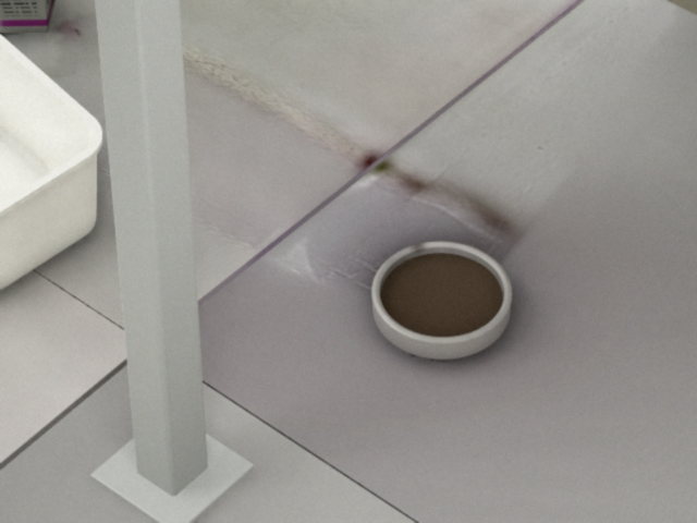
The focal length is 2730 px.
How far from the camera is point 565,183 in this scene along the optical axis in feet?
4.721

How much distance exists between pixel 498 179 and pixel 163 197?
0.330 meters

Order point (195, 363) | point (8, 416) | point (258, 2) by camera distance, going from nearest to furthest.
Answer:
1. point (195, 363)
2. point (8, 416)
3. point (258, 2)

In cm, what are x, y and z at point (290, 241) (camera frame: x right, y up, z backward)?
(-3.0, 1.0, -141.0)

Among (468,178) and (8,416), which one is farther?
(468,178)

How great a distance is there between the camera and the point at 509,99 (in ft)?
4.872

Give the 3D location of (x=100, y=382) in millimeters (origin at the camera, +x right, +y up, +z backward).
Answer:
(-122, -60, -1344)

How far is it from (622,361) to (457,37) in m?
0.255

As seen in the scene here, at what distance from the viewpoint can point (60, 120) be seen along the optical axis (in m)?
1.404

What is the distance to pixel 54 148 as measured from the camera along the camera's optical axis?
1.423 m

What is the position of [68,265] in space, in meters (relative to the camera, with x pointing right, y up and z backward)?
(-0.144, -0.002, -1.398)

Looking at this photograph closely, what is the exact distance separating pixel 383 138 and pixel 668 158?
0.499 feet

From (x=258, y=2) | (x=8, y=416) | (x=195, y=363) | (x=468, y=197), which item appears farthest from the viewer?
(x=258, y=2)

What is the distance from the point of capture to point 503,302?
1356 mm

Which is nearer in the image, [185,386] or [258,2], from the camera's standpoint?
[185,386]

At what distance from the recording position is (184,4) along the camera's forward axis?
1541mm

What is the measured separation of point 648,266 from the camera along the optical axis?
1396 millimetres

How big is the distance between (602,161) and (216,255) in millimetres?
215

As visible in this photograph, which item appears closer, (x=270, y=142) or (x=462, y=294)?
(x=462, y=294)

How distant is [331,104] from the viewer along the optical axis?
1.483 meters

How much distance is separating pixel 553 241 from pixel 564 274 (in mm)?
24

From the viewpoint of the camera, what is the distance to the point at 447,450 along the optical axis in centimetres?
131.0

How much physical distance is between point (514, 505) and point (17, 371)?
0.256 meters
